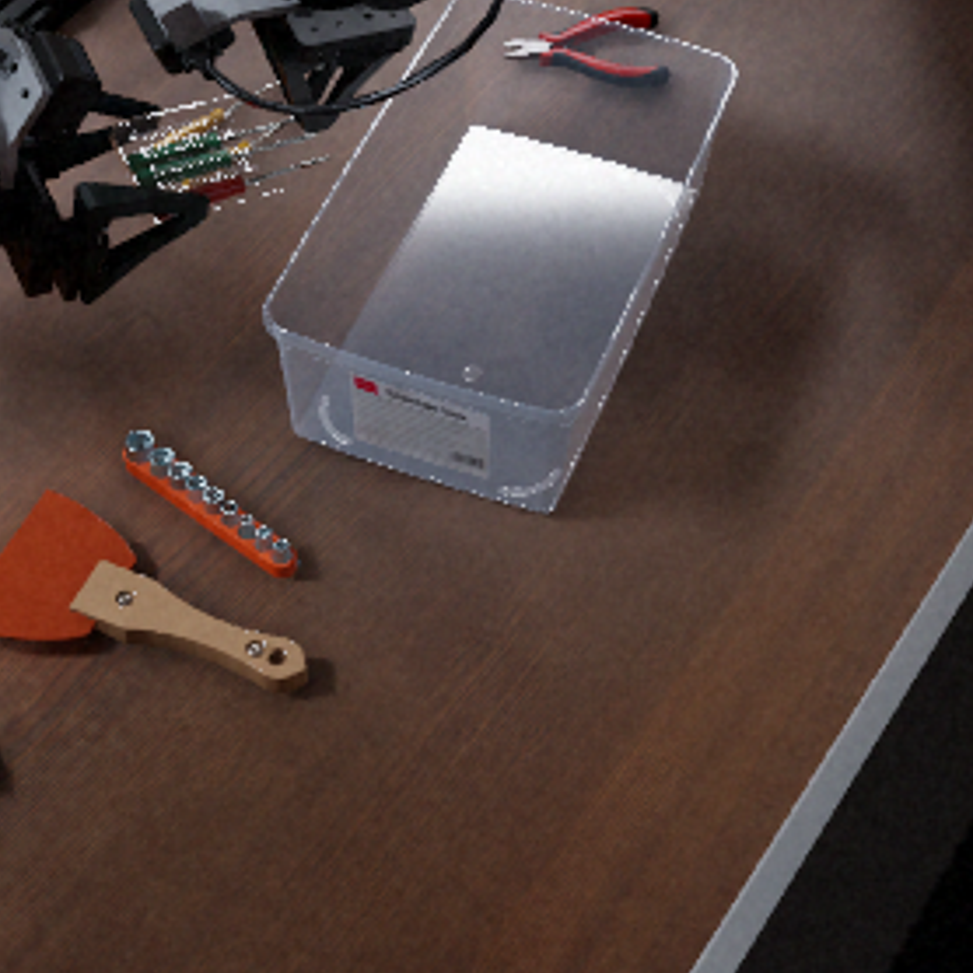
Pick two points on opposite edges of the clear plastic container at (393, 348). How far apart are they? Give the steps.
Actual size ≈ 18.9 cm
Opposite edges: (343, 169), (647, 307)
Size in the image = √((647 - 343)² + (307 - 169)²) = 334 px
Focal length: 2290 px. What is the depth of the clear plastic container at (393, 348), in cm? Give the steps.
Depth = focal length · actual size / size in the image = 2290 · 18.9 / 334 = 129.6 cm
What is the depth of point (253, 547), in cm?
123.7
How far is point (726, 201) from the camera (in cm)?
144.4
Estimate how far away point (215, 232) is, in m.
1.403
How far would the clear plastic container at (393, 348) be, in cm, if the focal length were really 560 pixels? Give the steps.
Depth = focal length · actual size / size in the image = 560 · 18.9 / 334 = 31.7 cm
